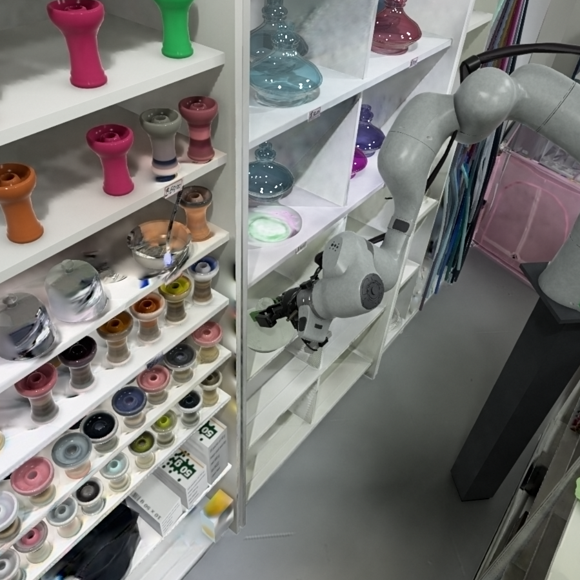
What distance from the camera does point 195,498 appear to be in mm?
1373

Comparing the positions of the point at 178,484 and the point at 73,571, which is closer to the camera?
the point at 73,571

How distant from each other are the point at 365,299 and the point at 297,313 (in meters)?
0.19

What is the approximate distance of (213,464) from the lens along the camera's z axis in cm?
136.5

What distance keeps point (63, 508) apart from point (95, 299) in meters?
0.45

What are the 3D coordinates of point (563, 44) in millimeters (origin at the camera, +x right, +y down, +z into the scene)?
(512, -460, 1012)

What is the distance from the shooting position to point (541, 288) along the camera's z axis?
4.156 ft

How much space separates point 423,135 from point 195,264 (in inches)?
20.11

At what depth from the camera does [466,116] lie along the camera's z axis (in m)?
1.03

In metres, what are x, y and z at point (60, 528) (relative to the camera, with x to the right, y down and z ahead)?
(-0.422, 0.438, 0.974)

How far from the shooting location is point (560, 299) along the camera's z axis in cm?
123.0

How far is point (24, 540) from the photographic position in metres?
0.91

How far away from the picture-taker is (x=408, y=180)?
1.08 meters

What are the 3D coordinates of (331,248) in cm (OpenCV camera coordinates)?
(8.5, -8.4, 109.3)

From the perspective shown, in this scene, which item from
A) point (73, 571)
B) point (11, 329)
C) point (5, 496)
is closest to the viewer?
point (11, 329)

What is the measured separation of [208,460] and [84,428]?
48.2cm

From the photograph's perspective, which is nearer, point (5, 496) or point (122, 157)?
point (122, 157)

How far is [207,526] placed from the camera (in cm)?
157.5

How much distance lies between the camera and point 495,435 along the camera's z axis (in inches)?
63.68

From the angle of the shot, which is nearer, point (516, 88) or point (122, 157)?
point (122, 157)

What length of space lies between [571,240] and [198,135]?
0.85 metres

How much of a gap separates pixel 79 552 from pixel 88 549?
1.7cm

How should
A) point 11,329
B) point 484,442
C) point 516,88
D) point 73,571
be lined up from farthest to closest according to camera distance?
point 484,442
point 73,571
point 516,88
point 11,329
